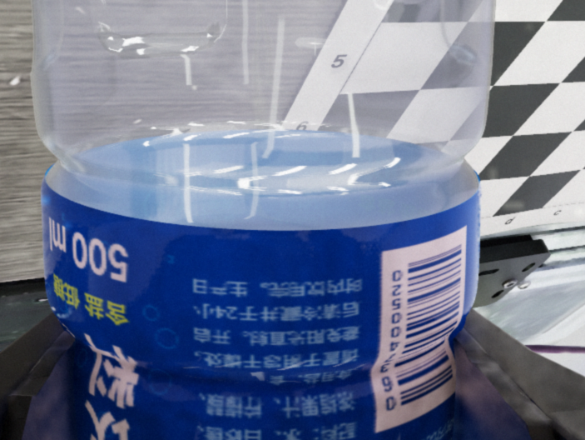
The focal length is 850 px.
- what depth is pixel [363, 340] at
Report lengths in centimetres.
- 10.2 centimetres
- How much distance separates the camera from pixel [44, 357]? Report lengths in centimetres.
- 10.7 centimetres
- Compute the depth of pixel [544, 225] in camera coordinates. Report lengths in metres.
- 0.530 metres
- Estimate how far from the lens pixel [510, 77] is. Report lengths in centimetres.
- 35.5 centimetres
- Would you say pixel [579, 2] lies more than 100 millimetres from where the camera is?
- Yes
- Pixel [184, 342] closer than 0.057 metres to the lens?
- No
